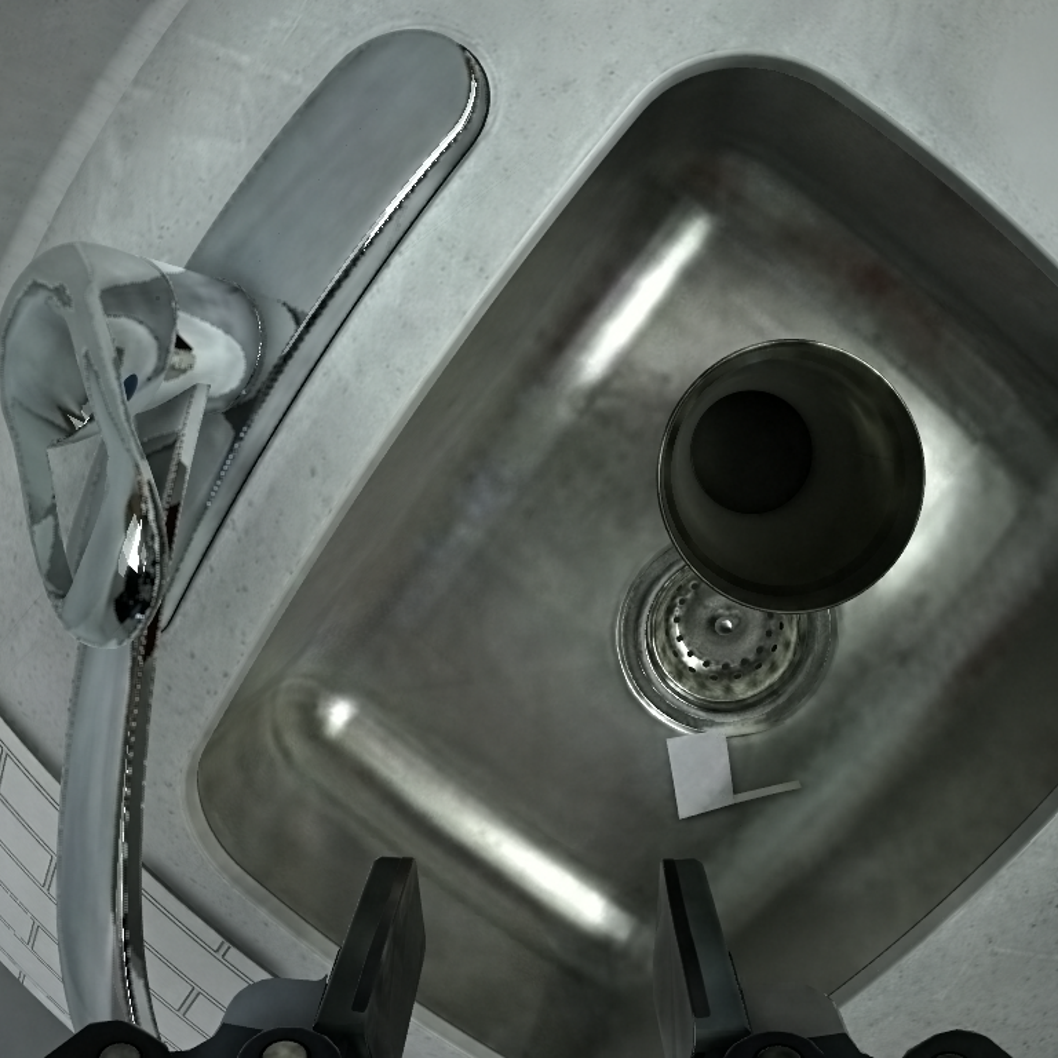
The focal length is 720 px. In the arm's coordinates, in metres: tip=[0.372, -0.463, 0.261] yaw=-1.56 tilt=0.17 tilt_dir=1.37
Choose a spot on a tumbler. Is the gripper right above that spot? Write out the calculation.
Tumbler: pixel (750, 442)
Where the gripper would land: (637, 570)
Gap right in the picture ~ 0.056 m
Gap up in the picture ~ 0.066 m
Picture right, in the arm's axes = (cos(yaw), sin(yaw)) = (cos(-1.56), sin(-1.56)) = (0.011, -1.000)
Picture up, in the arm's axes = (-sin(yaw), cos(yaw)) = (1.000, 0.011)
Move = gap right * picture right + gap up * picture up = 0.056 * (0.011, -1.000) + 0.066 * (1.000, 0.011) = (0.067, -0.055) m
New position = tip + move = (0.372, -0.463) + (0.067, -0.055) = (0.439, -0.518) m
Length of the move = sqrt(0.067**2 + (-0.055)**2) = 0.087 m
Lined up (within 0.02 m)? 0.087 >= 0.02, so no
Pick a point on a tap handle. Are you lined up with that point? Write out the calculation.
Tap handle: pixel (51, 331)
Where the gripper would land: (637, 570)
Gap right in the picture ~ -0.109 m
Gap up in the picture ~ 0.099 m
Picture right, in the arm's axes = (cos(yaw), sin(yaw)) = (cos(-1.56), sin(-1.56)) = (0.011, -1.000)
Picture up, in the arm's axes = (-sin(yaw), cos(yaw)) = (1.000, 0.011)
Move = gap right * picture right + gap up * picture up = -0.109 * (0.011, -1.000) + 0.099 * (1.000, 0.011) = (0.098, 0.110) m
New position = tip + move = (0.372, -0.463) + (0.098, 0.110) = (0.470, -0.353) m
Length of the move = sqrt(0.098**2 + 0.110**2) = 0.147 m
Lined up (within 0.02 m)? 0.147 >= 0.02, so no
